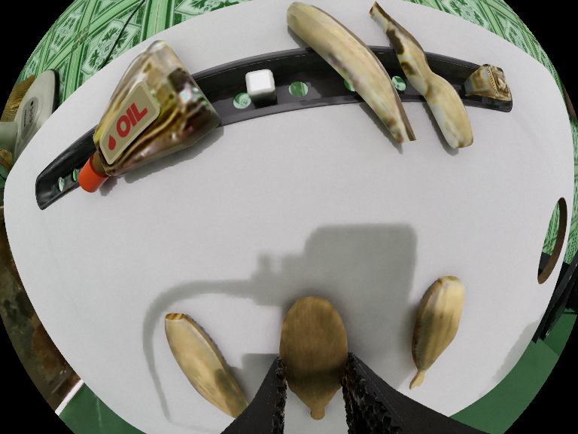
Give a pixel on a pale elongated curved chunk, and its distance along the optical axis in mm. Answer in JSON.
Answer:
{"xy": [320, 29], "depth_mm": 43}

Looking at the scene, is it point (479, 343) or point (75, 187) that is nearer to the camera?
point (75, 187)

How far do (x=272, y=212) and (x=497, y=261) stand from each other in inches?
4.79

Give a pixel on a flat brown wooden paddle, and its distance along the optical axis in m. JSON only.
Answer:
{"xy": [322, 356], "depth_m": 0.070}

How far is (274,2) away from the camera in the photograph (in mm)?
49

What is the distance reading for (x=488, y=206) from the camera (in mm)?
66

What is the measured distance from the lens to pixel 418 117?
0.059 metres

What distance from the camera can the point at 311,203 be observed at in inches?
2.60

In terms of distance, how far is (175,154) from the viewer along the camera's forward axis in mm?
62

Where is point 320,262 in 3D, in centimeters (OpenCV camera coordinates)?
(1.1, 1.6, 7.0)

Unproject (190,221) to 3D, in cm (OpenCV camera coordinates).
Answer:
(-3.4, 0.2, 6.7)

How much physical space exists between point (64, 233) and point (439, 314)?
194 millimetres

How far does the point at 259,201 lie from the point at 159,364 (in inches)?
4.58

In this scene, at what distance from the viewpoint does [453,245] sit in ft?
0.228

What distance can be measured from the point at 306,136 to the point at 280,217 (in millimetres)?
27

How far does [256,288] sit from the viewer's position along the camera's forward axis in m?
0.073

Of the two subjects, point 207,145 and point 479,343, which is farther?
point 479,343

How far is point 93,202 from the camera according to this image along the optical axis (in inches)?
2.59
